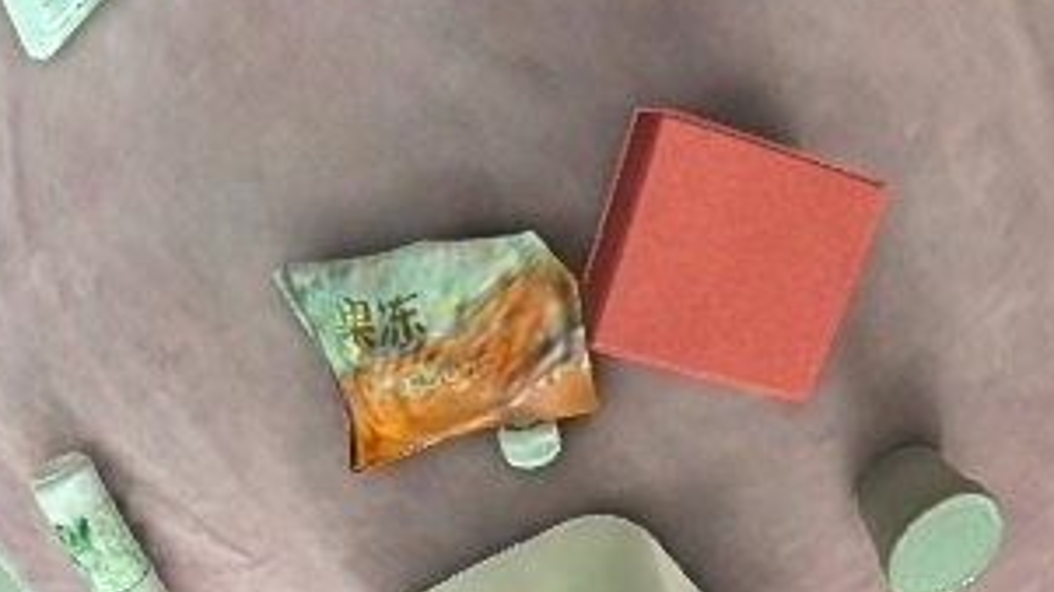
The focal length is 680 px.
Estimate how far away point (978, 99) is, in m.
0.242
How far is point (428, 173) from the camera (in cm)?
25.0
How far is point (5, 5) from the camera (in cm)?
23.6
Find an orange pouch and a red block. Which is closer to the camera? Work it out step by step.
Orange pouch: pixel (495, 317), depth: about 23.2 cm
Red block: pixel (765, 313), depth: about 18.5 cm
Compare the depths: 18.5 < 23.2
Closer: red block
